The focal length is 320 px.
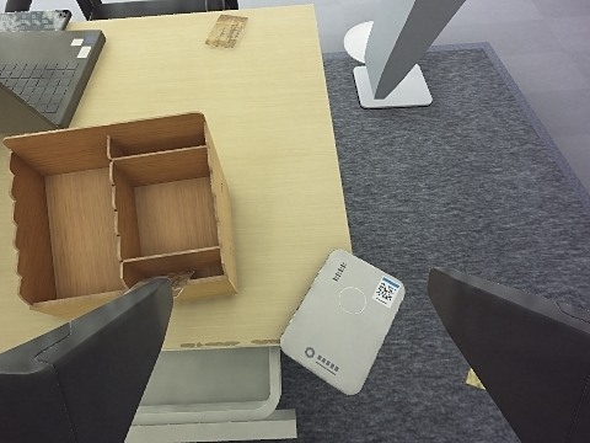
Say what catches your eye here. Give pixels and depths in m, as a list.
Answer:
- brown card (224, 27): 0.557 m
- flat white box (360, 325): 0.319 m
- brown box (68, 236): 0.324 m

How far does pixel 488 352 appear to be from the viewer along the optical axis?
0.283 feet

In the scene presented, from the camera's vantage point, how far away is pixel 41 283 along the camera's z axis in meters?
0.301

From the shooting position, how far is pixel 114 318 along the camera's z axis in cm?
7.1

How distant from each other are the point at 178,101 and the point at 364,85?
47.15 inches

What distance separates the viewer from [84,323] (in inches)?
2.71

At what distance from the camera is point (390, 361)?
98.3cm

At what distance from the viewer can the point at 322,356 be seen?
305 millimetres

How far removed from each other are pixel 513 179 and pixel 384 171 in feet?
1.578

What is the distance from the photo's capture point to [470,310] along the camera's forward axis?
91mm

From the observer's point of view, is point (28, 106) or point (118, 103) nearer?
point (28, 106)

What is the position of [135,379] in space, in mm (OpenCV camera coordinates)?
(-41, 40, 79)

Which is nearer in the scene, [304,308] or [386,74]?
[304,308]

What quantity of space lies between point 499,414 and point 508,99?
1250 millimetres

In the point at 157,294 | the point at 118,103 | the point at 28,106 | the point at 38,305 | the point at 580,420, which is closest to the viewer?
the point at 580,420

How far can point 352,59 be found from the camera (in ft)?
5.192

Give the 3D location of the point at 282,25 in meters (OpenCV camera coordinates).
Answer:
(-0.025, -0.345, 0.562)

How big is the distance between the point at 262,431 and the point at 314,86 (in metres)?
0.455
